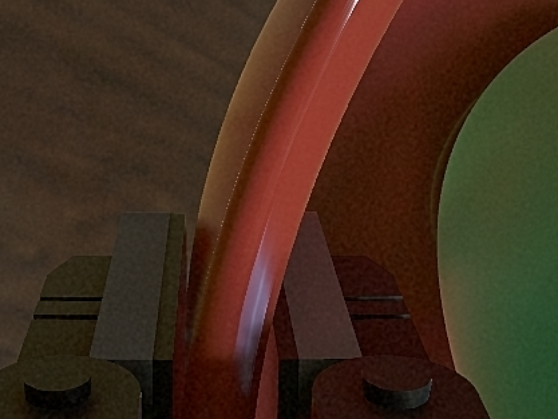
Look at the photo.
Q: I'd like to know the distance between point [539, 172] and point [356, 67]. Answer in millimetres. Format: JSON
A: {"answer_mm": 41}
Q: Give the depth of point [177, 82] relative to the camera. Answer in millimetres. Format: JSON
A: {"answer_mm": 211}
Q: Which is nearer to us in this shot, point [434, 2] or point [307, 344]? Format: JSON
A: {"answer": "point [307, 344]"}
Q: How far would I have to move to get from point [434, 2] to point [177, 82] in a straight line? Answer in millimetres. Format: JSON
A: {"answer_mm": 68}
Q: How far is point [356, 67] from me, looking through this camera? Answer in millimetres. Format: JSON
A: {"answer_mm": 93}
Q: Say which is more distant from the camera: point [539, 172] or point [34, 114]. Format: JSON
A: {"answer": "point [34, 114]"}
Q: What distance is point [301, 354] from the camera at? Answer in millimetres. Format: JSON
A: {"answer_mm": 96}
